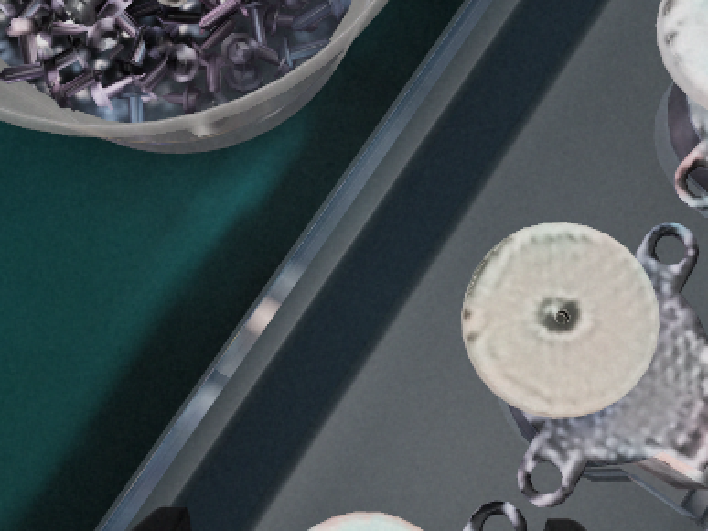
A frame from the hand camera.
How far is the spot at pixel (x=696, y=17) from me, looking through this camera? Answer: 13.7 cm
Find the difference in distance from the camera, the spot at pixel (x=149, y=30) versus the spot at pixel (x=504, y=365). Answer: 2.1 cm
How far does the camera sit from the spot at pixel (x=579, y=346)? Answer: 13.1 cm
